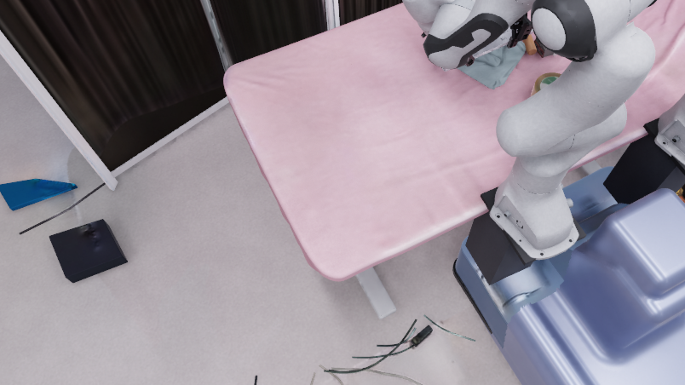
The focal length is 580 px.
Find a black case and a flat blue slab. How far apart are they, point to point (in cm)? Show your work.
Black case: pixel (76, 251), depth ≈ 211.7 cm
Flat blue slab: pixel (20, 198), depth ≈ 227.7 cm
Gap in the image plane ≈ 35.7 cm
Depth gap = 227.7 - 211.7 = 16.0 cm
Distance = √(gap in the image plane² + depth gap²) = √(35.7² + 16.0²) = 39.1 cm
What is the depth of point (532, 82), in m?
1.625
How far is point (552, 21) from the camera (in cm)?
81.4
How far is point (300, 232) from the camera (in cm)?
140.2
